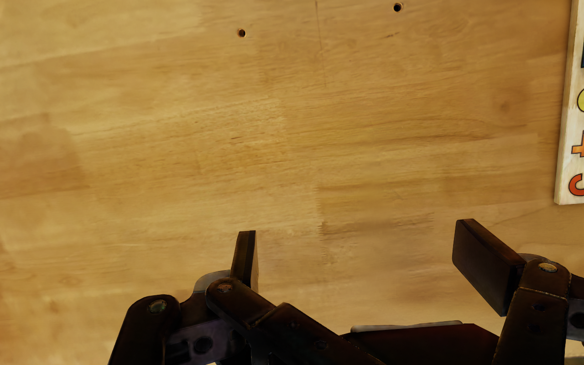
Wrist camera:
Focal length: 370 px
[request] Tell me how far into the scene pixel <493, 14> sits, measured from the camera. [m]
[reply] 0.361 meters, roughly.
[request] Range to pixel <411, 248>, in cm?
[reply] 44.7 centimeters or so.
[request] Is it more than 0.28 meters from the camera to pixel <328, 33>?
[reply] Yep.
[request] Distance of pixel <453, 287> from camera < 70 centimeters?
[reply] Yep.
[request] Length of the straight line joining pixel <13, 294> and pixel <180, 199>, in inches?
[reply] It's about 11.7 inches.
